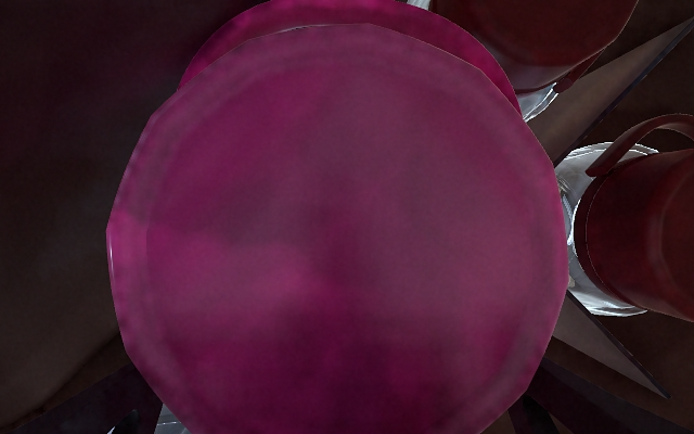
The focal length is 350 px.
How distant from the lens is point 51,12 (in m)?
0.076

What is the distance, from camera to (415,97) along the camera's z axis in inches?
3.13

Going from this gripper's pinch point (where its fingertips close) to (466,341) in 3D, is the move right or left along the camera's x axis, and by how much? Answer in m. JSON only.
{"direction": "right", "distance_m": 0.031}

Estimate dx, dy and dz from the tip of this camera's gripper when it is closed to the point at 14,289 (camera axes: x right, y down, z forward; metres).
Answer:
(-0.132, -0.014, 0.039)

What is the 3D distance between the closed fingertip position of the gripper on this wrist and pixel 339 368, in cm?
2.7

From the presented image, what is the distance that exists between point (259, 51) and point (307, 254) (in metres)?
0.046

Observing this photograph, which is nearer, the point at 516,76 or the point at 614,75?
the point at 516,76

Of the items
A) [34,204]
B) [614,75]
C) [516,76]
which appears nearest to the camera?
[34,204]

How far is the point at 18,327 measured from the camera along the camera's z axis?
17.7cm

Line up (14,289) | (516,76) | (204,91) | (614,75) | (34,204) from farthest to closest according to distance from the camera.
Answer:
(614,75)
(516,76)
(14,289)
(34,204)
(204,91)

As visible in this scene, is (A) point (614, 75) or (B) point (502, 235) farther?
(A) point (614, 75)

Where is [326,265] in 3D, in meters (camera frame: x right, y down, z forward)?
(-0.005, 0.011, 0.079)

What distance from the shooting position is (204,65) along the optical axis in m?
0.122

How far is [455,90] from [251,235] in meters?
0.057

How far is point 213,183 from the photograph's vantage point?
0.257 feet

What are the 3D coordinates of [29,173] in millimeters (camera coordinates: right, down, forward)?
(-94, -13, 104)

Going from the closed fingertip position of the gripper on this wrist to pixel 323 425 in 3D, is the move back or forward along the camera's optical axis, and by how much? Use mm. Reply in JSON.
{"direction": "back", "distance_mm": 25}

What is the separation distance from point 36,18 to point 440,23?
117mm

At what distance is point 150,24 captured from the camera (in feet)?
0.323

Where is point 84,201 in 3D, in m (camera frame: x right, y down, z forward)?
(-0.104, -0.006, 0.139)

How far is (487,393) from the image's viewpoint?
0.265ft

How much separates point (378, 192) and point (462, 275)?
0.027 metres

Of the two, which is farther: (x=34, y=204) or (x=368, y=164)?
(x=34, y=204)

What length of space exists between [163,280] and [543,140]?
0.224 meters

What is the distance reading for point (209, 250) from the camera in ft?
0.257

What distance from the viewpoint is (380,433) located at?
80mm

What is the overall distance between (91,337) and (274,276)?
0.302m
